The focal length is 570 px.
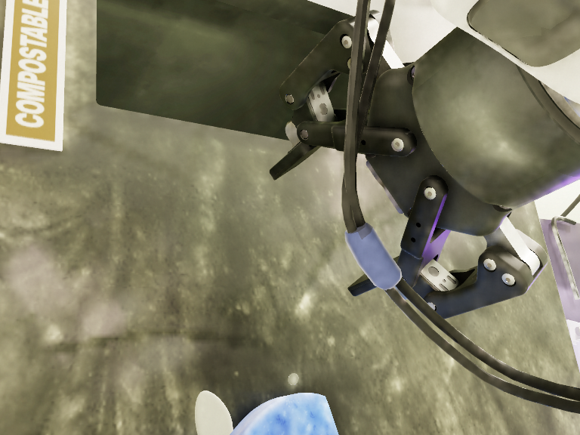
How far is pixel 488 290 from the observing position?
0.25m

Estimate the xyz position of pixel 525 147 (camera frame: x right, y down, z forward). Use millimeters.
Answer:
(79, -23, 189)

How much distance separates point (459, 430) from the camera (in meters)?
0.40

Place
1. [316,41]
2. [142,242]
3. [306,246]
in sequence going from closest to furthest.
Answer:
[142,242]
[306,246]
[316,41]

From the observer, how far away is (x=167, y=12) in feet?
1.84

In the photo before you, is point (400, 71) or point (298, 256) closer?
point (400, 71)

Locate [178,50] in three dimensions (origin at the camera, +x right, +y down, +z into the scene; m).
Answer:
(-0.120, -0.179, 0.618)

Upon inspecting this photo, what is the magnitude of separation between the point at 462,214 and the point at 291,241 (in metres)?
0.15

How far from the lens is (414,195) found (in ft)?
0.85

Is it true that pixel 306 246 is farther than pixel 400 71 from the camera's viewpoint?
Yes

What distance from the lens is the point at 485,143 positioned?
0.643 ft

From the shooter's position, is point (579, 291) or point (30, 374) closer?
point (30, 374)

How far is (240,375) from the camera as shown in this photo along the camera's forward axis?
0.33m

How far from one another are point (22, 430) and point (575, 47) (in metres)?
0.27

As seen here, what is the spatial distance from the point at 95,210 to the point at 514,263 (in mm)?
219

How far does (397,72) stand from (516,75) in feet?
0.22

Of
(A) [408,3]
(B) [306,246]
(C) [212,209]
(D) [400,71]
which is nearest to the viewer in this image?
(D) [400,71]

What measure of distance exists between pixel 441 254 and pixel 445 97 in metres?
0.27

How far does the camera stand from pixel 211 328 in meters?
0.33

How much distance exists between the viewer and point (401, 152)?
24.6 centimetres

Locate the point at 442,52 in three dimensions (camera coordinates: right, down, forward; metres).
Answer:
(0.056, -0.061, 0.209)

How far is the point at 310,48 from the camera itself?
64.1cm

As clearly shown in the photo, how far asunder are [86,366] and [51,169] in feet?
0.35
